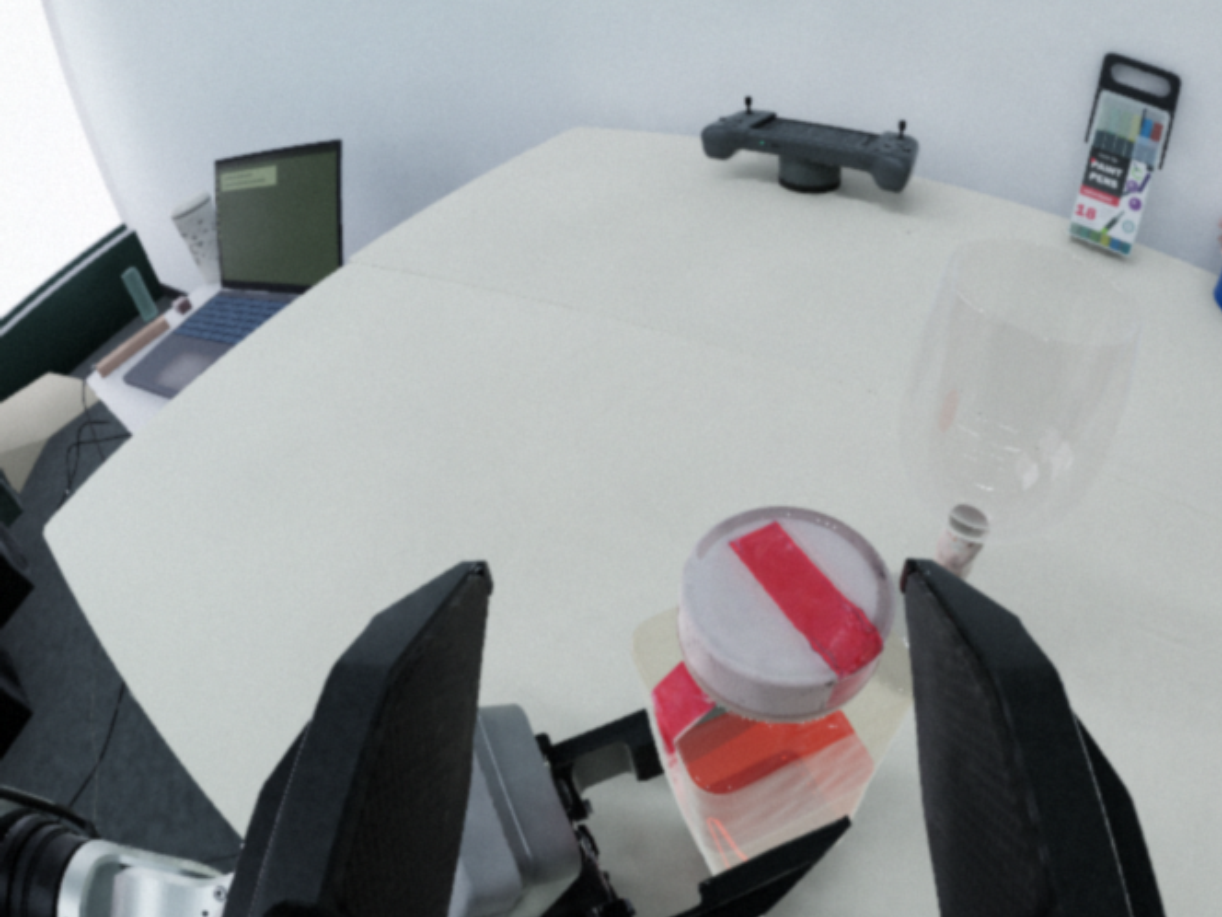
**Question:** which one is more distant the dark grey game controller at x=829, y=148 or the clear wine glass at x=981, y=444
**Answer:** The dark grey game controller.

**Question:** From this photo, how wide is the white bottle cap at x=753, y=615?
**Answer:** 36 mm.

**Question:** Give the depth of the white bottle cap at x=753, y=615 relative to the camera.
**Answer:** 112 mm.

